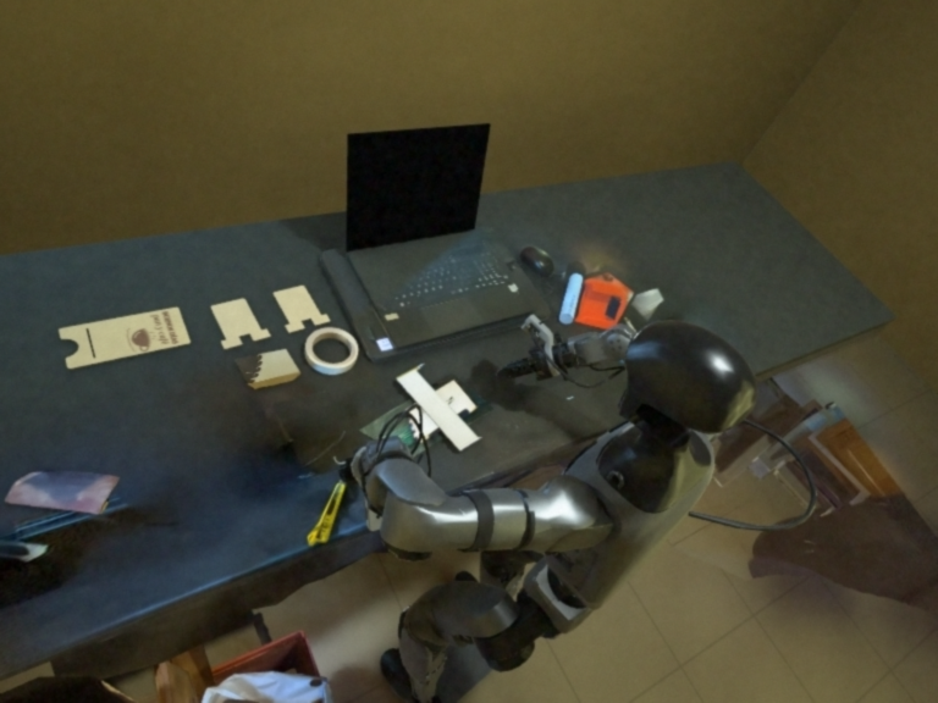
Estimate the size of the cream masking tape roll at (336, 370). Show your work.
Real span ~ 9.7 cm
Edges: (305, 350), (357, 350)
Span in pixels = 357 - 305 = 52 px
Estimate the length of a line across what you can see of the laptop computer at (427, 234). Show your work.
Real span ~ 41.9 cm
Edges: (405, 129), (450, 336)
Span in pixels = sqrt((450 - 405)**2 + (336 - 129)**2) = 212 px
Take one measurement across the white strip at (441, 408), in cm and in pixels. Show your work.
Real span ~ 18.8 cm
Edges: (409, 370), (472, 444)
Span in pixels = sqrt((472 - 409)**2 + (444 - 370)**2) = 97 px
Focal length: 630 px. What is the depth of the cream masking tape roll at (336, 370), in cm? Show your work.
Distance from the camera = focal length * real span / span in pixels = 630 * 9.7 / 52 = 117.5 cm
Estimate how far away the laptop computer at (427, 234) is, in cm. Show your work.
Distance from the camera = focal length * real span / span in pixels = 630 * 41.9 / 212 = 124.5 cm
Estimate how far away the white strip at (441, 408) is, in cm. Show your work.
Distance from the camera = focal length * real span / span in pixels = 630 * 18.8 / 97 = 122.1 cm
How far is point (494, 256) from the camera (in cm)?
145.5
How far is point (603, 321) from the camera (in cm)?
145.1
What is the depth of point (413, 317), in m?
1.26
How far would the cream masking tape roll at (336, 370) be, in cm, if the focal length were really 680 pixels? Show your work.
Distance from the camera = focal length * real span / span in pixels = 680 * 9.7 / 52 = 126.8 cm
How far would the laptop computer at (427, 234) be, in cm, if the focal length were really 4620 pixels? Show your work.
Distance from the camera = focal length * real span / span in pixels = 4620 * 41.9 / 212 = 913.1 cm
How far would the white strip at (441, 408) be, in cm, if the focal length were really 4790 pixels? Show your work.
Distance from the camera = focal length * real span / span in pixels = 4790 * 18.8 / 97 = 928.4 cm
